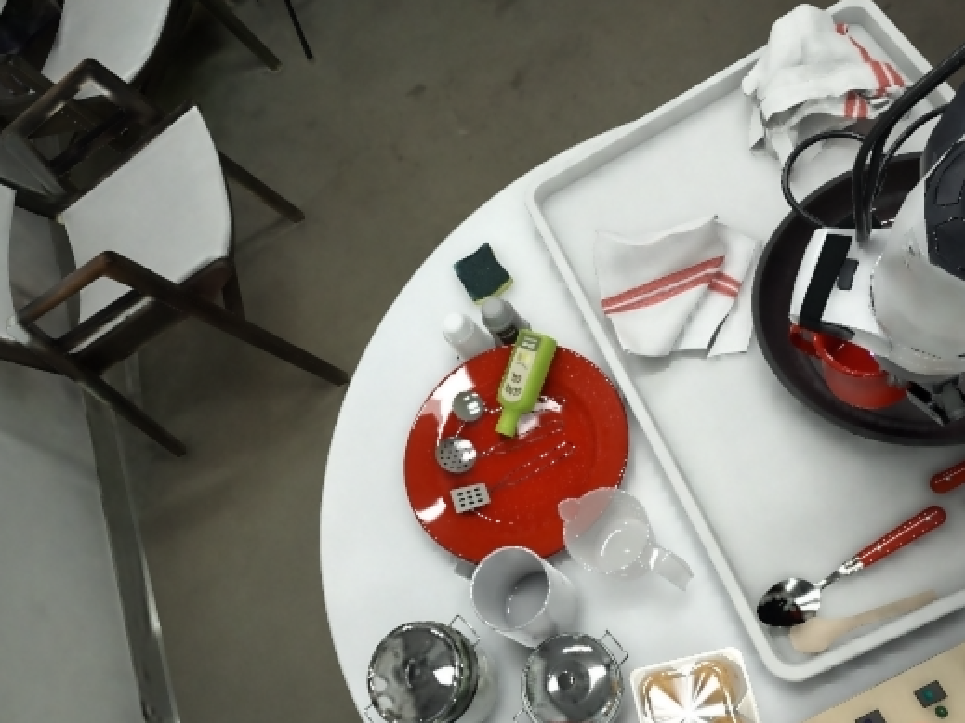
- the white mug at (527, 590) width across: 89 mm
